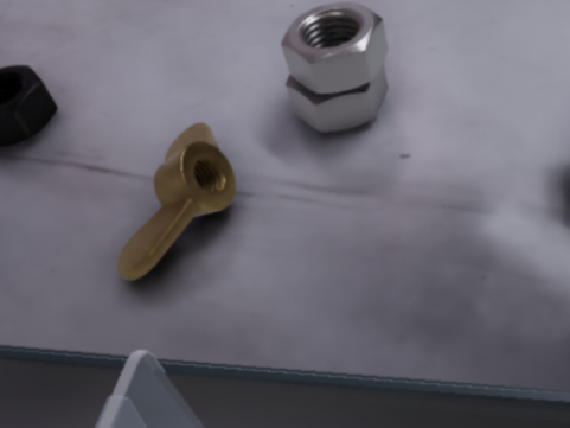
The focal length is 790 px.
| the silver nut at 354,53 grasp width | 1.0 in |
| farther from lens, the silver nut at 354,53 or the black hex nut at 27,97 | the black hex nut |
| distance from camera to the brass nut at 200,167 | 7.6 in |
